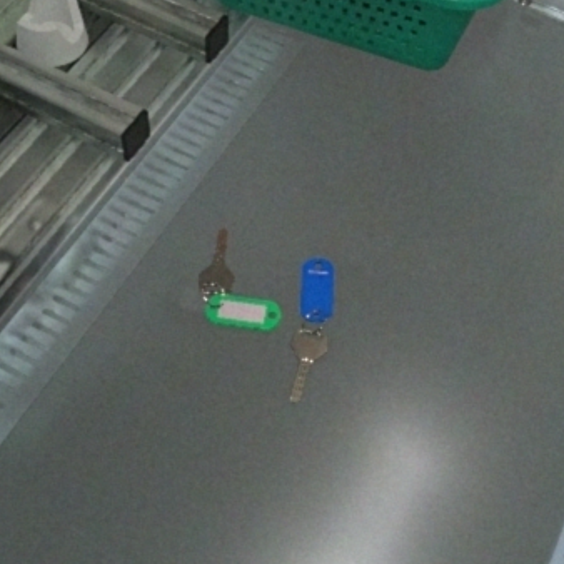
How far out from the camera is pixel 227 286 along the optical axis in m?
0.706

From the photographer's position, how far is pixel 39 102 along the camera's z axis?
75.9 centimetres

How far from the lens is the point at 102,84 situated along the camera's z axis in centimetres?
80.3

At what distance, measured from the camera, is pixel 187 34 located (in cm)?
79.9

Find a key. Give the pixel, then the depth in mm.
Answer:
[222,304], 698 mm

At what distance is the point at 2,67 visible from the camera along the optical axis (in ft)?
2.516

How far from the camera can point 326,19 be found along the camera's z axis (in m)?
0.797

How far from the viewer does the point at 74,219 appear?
0.737 metres
